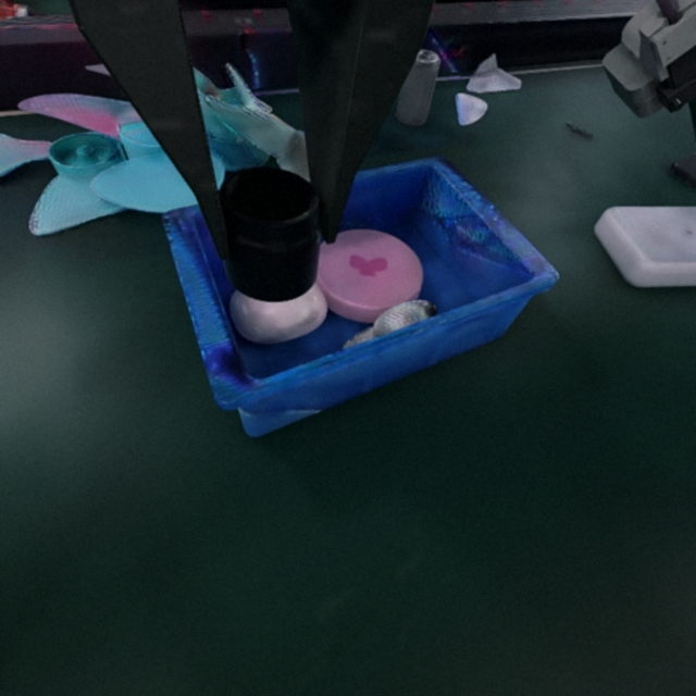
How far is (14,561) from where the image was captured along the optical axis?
18.5 centimetres

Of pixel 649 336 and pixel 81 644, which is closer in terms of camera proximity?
pixel 81 644

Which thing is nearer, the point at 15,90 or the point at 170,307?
the point at 170,307

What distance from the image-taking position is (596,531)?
0.711 ft

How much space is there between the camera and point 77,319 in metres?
0.26

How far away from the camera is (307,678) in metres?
0.17

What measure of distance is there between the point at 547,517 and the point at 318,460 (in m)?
0.12

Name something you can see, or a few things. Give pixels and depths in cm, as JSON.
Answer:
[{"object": "white power bank", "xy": [647, 258], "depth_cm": 30.8}, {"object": "white paper scrap", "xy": [497, 81], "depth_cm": 50.1}, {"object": "white rounded triangle", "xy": [469, 107], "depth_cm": 46.6}, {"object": "black small cup", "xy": [284, 199], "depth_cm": 16.4}]

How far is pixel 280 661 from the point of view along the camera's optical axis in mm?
174

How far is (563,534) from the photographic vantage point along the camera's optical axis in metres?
0.21

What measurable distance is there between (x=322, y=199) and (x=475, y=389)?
15.9cm

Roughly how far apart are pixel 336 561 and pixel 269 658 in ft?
0.15

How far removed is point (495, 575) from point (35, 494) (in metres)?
0.22

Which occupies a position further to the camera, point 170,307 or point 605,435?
point 170,307

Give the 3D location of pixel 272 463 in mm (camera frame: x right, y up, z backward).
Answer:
(-40, -61, -221)

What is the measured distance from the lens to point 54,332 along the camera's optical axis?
0.25m

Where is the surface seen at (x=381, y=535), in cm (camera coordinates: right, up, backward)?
(1.6, -9.1, -20.6)

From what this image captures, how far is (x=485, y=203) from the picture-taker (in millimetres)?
276
